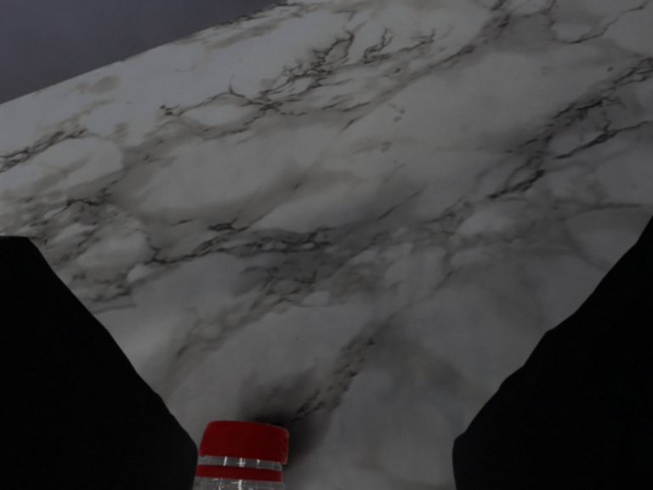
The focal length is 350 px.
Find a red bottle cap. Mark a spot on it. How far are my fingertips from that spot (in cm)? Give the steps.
Where the fingertips would meet: at (322, 432), depth ≈ 7.8 cm
Red bottle cap: at (217, 442), depth ≈ 11.7 cm
Forward = object depth - fingertip depth = 11.7 - 7.8 = 3.9 cm
Right of the fingertips ≈ -3.6 cm
Down from the fingertips ≈ 2.4 cm
Straight-line distance = √(forward² + right² + down²) = √(3.9² + (-3.6)² + 2.4²) = 5.8 cm
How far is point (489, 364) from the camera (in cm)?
14.1
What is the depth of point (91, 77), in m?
0.289
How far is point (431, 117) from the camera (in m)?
0.202
